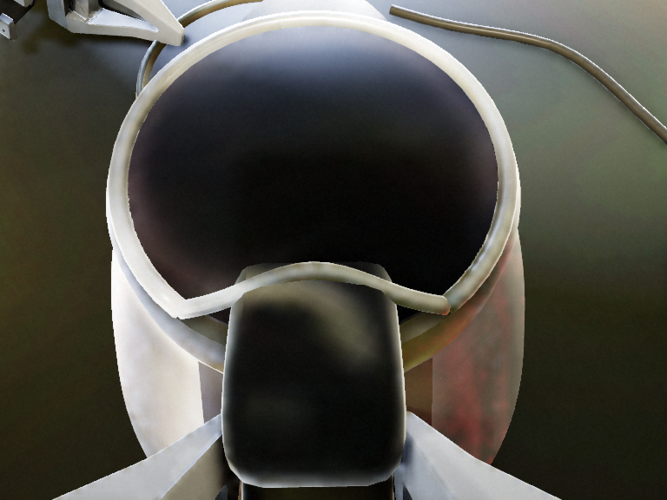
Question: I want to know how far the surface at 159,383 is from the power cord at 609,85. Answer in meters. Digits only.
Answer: 0.355

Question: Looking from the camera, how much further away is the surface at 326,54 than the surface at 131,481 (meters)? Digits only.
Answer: 0.060

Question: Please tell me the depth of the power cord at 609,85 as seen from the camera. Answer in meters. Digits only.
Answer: 0.401

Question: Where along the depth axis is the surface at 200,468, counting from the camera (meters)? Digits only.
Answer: 0.093

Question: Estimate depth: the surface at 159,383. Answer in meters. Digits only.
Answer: 0.145

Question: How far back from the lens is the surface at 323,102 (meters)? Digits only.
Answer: 0.133

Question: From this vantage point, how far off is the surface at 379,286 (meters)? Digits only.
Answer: 0.114

